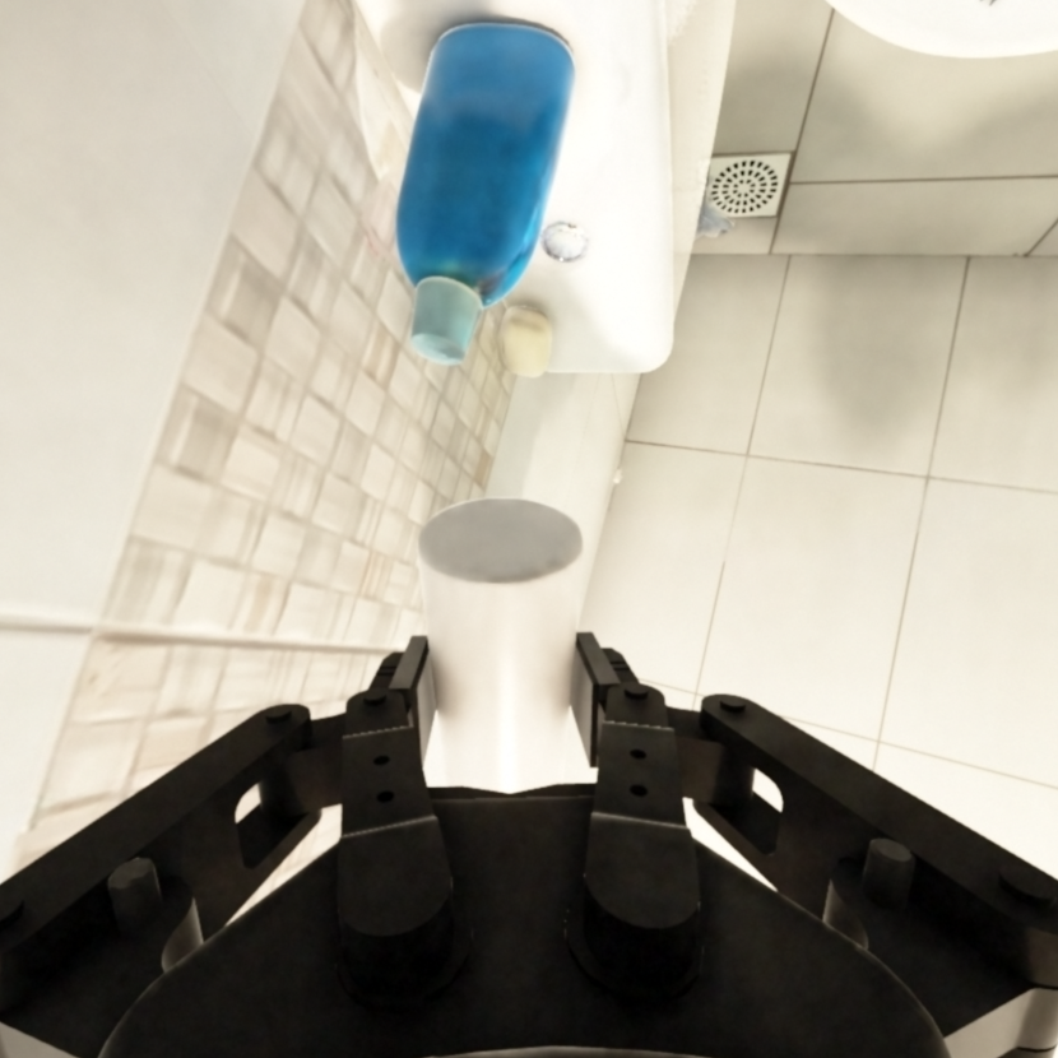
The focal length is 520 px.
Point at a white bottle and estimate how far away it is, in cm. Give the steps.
Pixel: (486, 691)
Edges: (428, 644), (574, 644)
Span in pixels = 574 - 428 = 146 px
Actual span: about 3.7 cm
Depth = focal length * actual span / span in pixels = 520 * 3.7 / 146 = 13.2 cm
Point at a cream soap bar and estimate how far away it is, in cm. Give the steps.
Pixel: (525, 356)
Edges: (500, 341), (551, 341)
Span in pixels = 551 - 500 = 51 px
Actual span: about 4.6 cm
Depth = focal length * actual span / span in pixels = 520 * 4.6 / 51 = 46.9 cm
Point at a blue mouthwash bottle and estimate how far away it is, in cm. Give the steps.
Pixel: (453, 176)
Edges: (452, 279), (516, 24)
Span in pixels = sqrt((516 - 452)^2 + (279 - 24)^2) = 263 px
Actual span: about 12.5 cm
Depth = focal length * actual span / span in pixels = 520 * 12.5 / 263 = 24.7 cm
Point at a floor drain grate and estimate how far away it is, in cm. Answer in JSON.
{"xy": [738, 193], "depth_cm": 112.0}
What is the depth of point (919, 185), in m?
1.01
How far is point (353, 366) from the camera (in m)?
0.32
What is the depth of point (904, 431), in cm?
110.6
